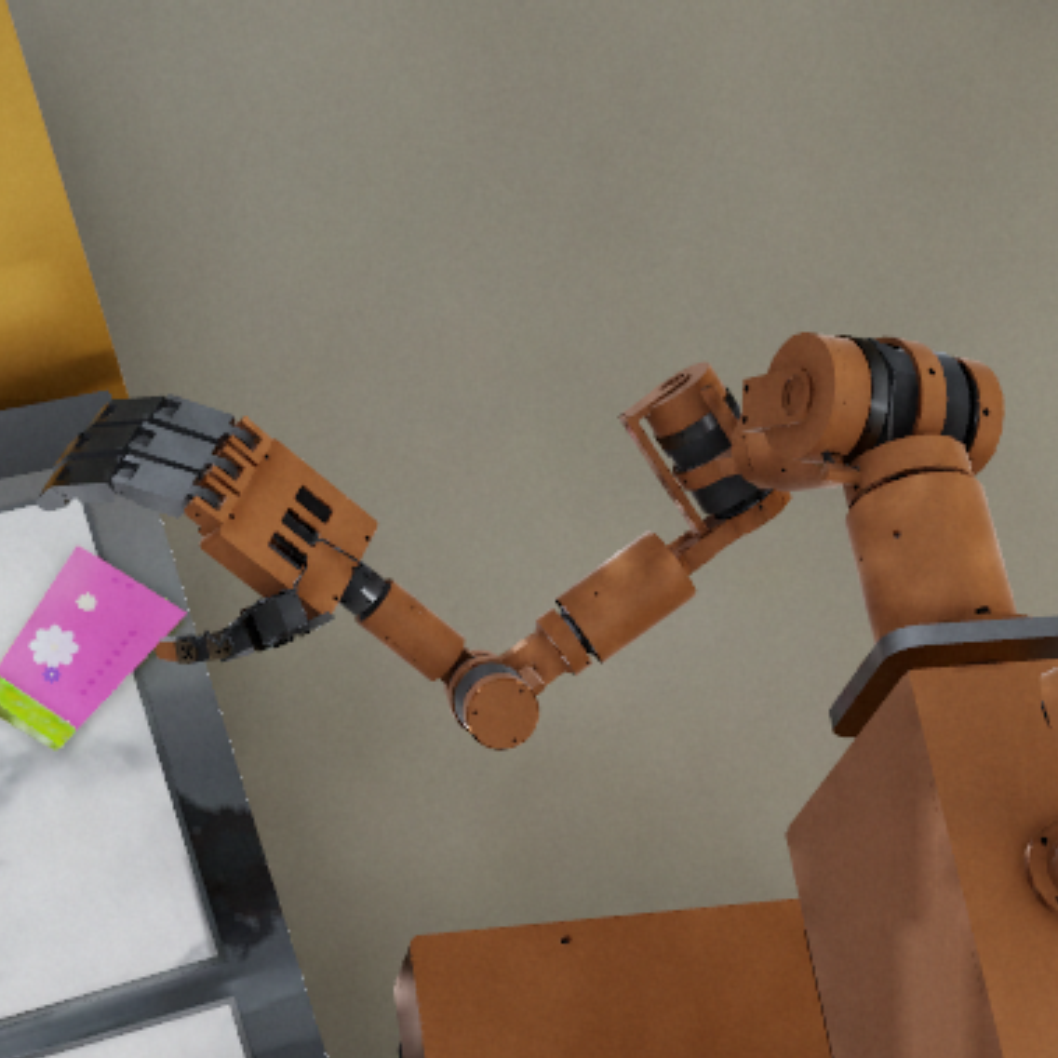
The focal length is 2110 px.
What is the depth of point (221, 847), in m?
2.149
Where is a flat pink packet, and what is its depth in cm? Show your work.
Location: (40, 668)
Endpoints: (20, 731), (132, 577)
Size in the image = √((132 − 20)² + (731 − 577)²) = 190 px
True size ≈ 20.8 cm
Distance = focal length × true size ÷ size in the image = 2110 × 20.8 ÷ 190 = 231.0 cm
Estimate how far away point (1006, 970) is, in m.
1.291
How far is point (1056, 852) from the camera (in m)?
1.314
